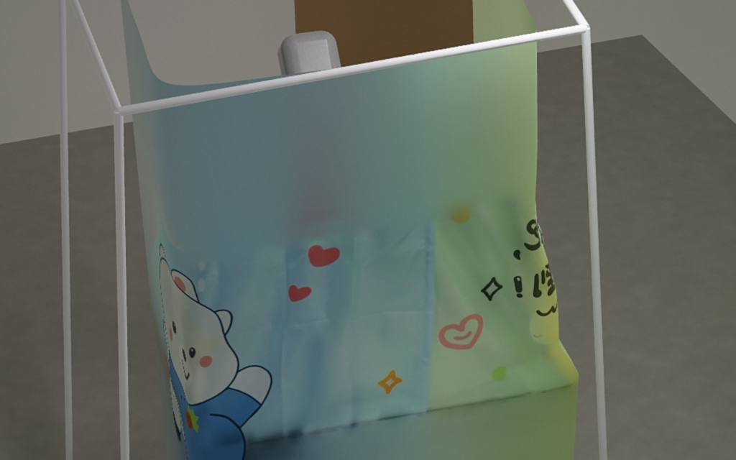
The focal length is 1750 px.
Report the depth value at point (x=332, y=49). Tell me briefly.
Around 4.54 m.
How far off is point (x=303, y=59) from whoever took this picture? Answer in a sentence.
Its depth is about 4.51 m.
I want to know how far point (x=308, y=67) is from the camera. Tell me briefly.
Around 4.51 m.
